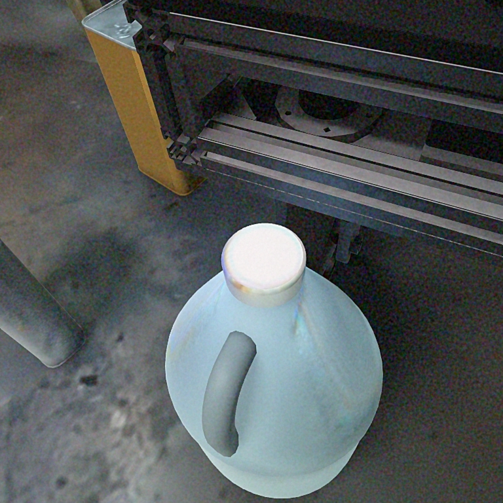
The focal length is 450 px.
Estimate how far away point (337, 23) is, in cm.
19.9
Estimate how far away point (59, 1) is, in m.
0.977
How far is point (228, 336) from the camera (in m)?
0.237
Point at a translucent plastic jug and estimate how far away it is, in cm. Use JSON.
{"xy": [278, 407], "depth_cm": 25.1}
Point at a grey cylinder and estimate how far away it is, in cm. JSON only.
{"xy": [45, 316], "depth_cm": 44.5}
